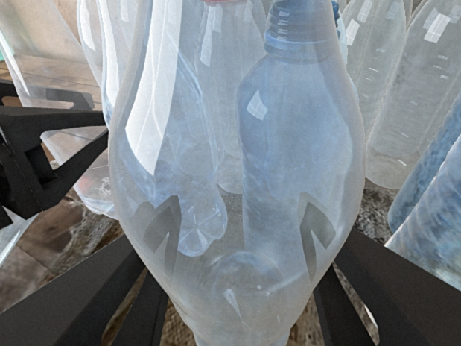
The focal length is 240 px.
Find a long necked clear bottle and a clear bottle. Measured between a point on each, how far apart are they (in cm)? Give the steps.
Long necked clear bottle: pixel (34, 57), depth ≈ 14.6 cm
Clear bottle: pixel (208, 192), depth ≈ 3.3 cm
Offset across the image ≈ 13.7 cm
Depth offset = 14.6 − 3.3 = 11.3 cm
Straight-line distance = √(offset across the image² + depth offset²) = √(13.7² + 11.3²) = 17.8 cm
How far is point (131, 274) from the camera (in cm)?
6.4
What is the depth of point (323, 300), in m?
0.085
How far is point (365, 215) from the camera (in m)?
0.250
